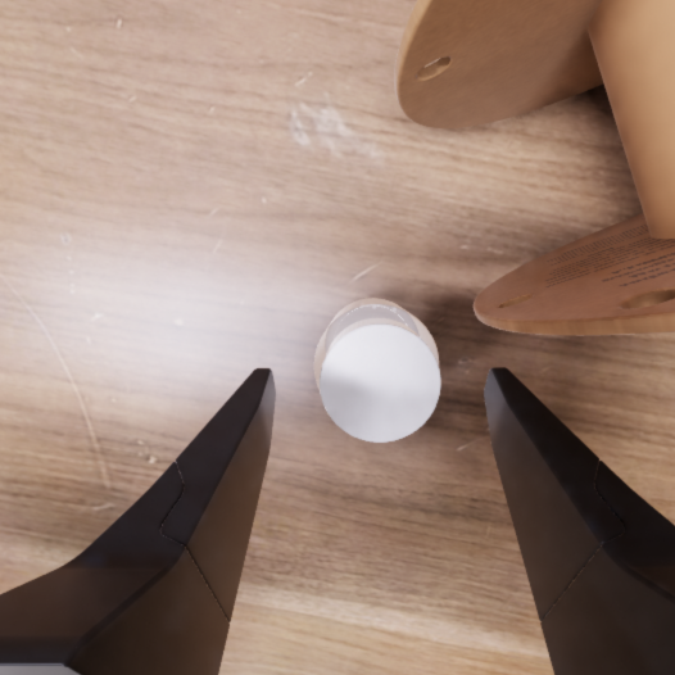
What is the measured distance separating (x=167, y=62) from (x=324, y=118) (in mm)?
73

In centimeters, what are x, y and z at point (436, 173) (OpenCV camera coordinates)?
(4.6, -7.4, 19.7)

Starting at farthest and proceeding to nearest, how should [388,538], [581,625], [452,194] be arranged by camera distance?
[388,538] → [452,194] → [581,625]

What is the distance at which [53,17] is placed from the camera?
0.648ft

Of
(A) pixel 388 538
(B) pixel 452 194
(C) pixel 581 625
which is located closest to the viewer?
(C) pixel 581 625

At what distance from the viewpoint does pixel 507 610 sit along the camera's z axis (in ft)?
0.733

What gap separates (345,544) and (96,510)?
125 mm

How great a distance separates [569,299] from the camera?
0.088m

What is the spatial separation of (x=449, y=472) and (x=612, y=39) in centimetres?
18.0

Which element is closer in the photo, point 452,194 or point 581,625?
point 581,625

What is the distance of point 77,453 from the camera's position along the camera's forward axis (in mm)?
224

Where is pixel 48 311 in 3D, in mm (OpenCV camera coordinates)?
(-136, -13, 215)

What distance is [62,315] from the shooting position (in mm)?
215

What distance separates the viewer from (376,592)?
22.6 cm

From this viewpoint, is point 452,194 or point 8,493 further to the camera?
point 8,493

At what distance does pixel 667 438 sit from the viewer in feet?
0.681

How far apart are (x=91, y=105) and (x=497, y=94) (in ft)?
0.571

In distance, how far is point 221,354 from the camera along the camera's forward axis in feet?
0.700

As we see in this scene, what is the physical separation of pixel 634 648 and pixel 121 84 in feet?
0.824

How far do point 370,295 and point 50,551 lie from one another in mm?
206

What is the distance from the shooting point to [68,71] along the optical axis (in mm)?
200

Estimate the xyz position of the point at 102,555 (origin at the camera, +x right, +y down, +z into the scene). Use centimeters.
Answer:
(-3.6, 3.4, 7.1)
